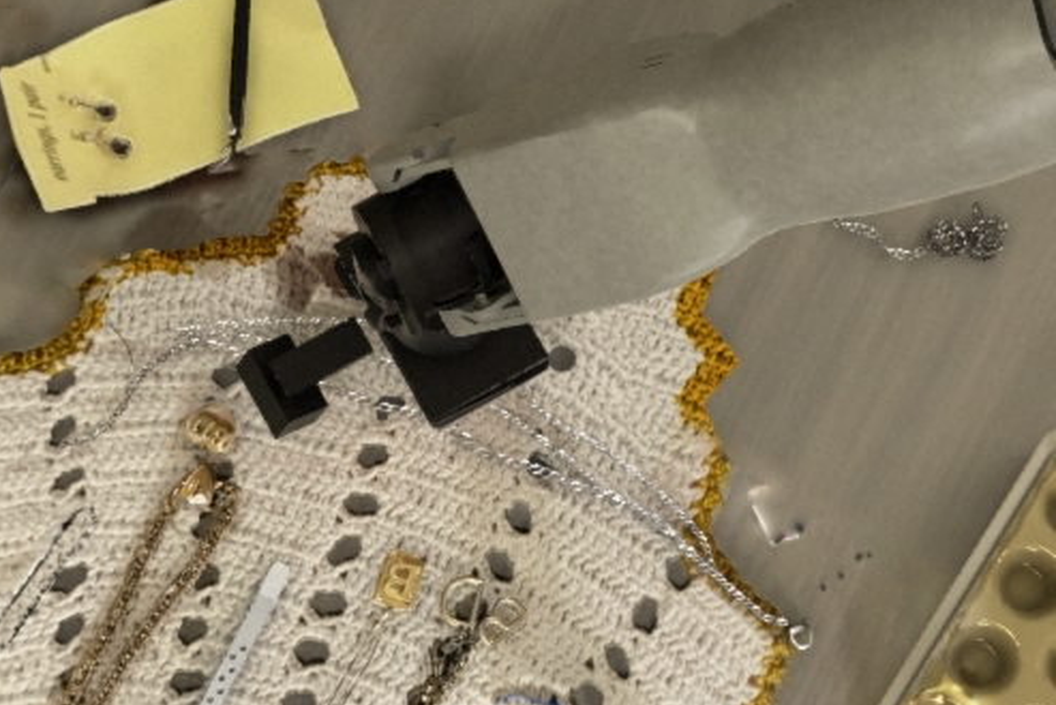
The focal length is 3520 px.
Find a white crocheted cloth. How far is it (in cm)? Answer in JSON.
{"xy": [7, 530], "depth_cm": 187.9}
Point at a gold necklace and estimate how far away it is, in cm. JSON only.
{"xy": [202, 485], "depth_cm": 187.0}
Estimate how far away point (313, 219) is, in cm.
190.7
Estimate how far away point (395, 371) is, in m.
1.885
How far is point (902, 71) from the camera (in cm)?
143.9
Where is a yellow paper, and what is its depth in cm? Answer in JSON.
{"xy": [80, 114], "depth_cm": 192.5}
